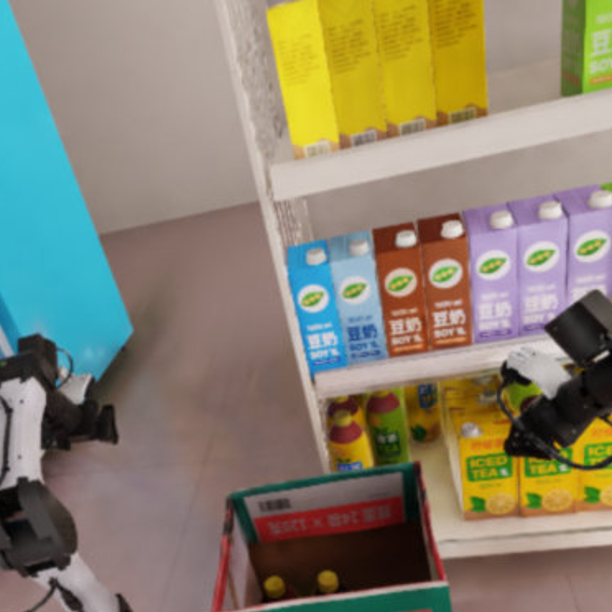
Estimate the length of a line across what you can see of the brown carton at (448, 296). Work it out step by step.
True size ≈ 20.0 cm
Opposite edges: (440, 215), (453, 346)
Size in the image = √((453 − 440)² + (346 − 215)²) = 132 px
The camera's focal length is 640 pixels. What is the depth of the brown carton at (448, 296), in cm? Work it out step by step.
Depth = focal length × true size ÷ size in the image = 640 × 20.0 ÷ 132 = 97.0 cm
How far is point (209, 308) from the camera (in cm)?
260.6
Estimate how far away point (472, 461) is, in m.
1.107
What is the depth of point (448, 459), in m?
1.336
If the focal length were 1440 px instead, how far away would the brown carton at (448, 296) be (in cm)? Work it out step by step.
Depth = focal length × true size ÷ size in the image = 1440 × 20.0 ÷ 132 = 218.2 cm
